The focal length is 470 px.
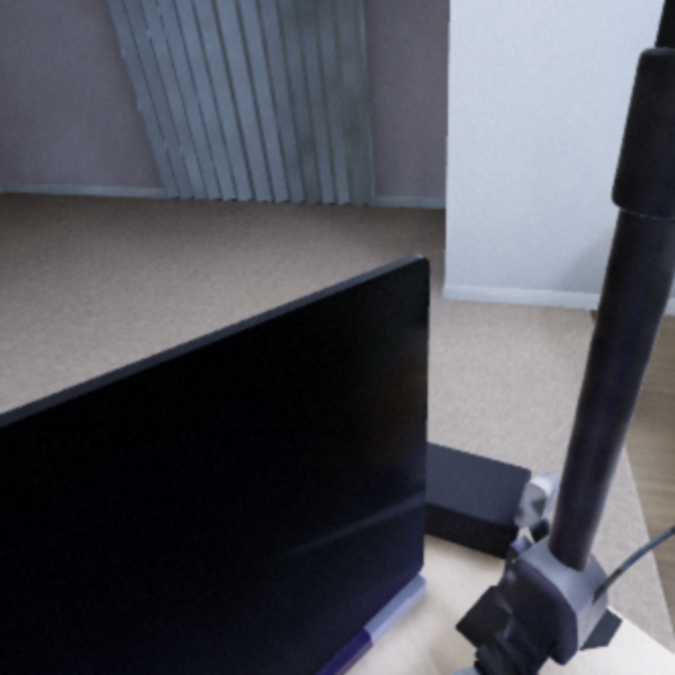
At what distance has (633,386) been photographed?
0.615 ft

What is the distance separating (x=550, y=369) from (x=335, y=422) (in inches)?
69.22

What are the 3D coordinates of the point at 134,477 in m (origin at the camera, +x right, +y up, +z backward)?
(-0.068, -0.051, -0.182)

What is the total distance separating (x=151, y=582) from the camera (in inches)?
8.07

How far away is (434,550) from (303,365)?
29.0 cm

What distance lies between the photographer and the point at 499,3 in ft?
5.52

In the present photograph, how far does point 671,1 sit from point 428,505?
0.37 meters

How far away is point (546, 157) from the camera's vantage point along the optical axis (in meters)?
1.88

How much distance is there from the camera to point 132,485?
7.20 inches

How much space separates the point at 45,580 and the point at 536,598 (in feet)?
0.80

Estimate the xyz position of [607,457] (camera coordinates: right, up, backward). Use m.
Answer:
(0.134, -0.060, -0.210)

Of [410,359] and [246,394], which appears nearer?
[246,394]

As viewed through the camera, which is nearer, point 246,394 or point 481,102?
point 246,394

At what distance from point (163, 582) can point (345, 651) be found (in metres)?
0.19

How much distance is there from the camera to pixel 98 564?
187 millimetres

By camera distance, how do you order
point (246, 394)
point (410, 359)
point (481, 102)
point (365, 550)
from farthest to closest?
point (481, 102)
point (365, 550)
point (410, 359)
point (246, 394)

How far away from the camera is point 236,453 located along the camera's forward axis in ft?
0.68

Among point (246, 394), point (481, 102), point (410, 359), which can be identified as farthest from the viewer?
point (481, 102)

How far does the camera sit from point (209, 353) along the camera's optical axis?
18.1 centimetres

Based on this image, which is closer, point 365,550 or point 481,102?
point 365,550

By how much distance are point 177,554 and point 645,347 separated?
8.38 inches

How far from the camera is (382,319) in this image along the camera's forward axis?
0.754ft

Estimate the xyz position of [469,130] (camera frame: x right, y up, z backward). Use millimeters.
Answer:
(576, 848, -1933)
